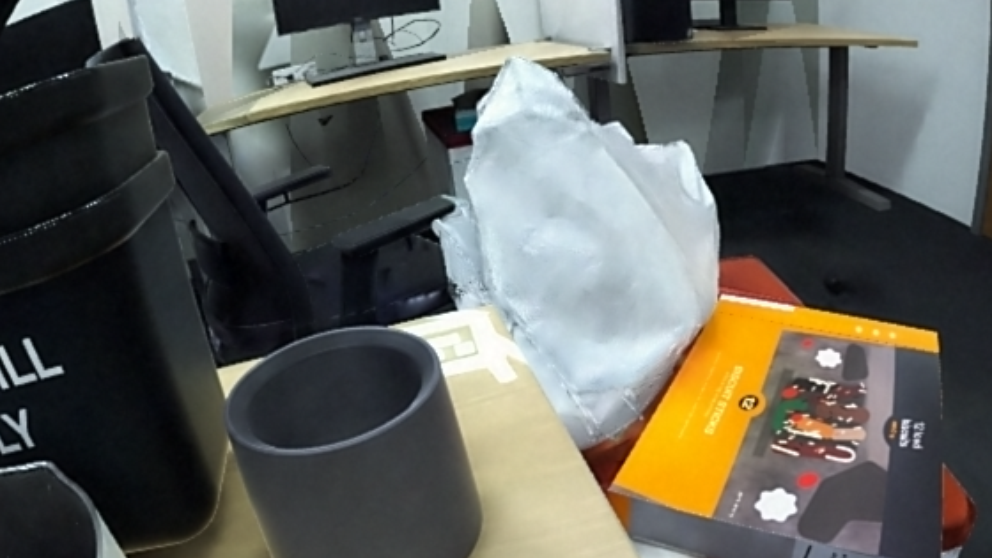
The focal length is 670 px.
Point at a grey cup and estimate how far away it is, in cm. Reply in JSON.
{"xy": [335, 447], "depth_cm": 21.2}
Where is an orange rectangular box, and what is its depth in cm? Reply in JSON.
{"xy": [771, 427], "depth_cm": 53.0}
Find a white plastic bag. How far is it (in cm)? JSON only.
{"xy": [603, 255], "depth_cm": 57.4}
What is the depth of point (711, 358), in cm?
63.1
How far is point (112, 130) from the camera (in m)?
0.215
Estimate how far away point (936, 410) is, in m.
0.517
